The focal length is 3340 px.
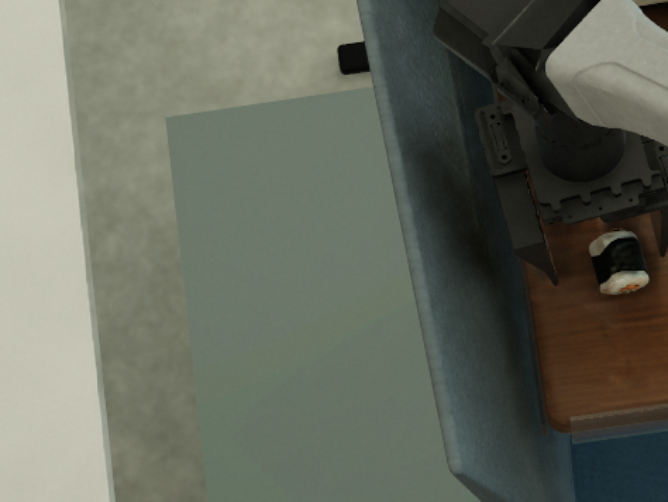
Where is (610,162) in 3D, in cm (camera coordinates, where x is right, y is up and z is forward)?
(17.6, 5.6, 212.1)

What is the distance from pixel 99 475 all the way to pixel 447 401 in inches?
9.51

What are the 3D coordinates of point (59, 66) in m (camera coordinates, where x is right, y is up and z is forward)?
(-0.184, 0.123, 2.236)

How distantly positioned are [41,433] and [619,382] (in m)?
0.381

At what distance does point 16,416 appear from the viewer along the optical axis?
216.4 cm

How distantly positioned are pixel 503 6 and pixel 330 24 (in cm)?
96.2

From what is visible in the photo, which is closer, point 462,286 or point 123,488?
point 462,286

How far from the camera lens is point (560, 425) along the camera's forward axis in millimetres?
2201

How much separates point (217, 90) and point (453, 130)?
2.533ft

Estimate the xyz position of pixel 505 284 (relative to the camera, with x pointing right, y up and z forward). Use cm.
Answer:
(11.7, -2.3, 227.5)

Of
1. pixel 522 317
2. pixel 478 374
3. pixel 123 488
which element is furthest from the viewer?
pixel 123 488

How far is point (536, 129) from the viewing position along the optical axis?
82.53 inches

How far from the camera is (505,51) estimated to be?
1986 millimetres

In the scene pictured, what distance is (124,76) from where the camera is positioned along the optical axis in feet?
9.866

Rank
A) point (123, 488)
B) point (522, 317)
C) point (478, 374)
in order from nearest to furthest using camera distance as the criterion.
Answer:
point (478, 374), point (522, 317), point (123, 488)

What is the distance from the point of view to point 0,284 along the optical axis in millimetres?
2192

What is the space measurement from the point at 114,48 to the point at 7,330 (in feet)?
2.845

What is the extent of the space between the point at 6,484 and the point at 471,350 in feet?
1.023

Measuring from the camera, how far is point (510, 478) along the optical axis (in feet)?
7.045

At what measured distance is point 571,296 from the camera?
222.1 centimetres

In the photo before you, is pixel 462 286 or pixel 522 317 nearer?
pixel 462 286

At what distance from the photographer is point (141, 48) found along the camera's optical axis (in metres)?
3.014
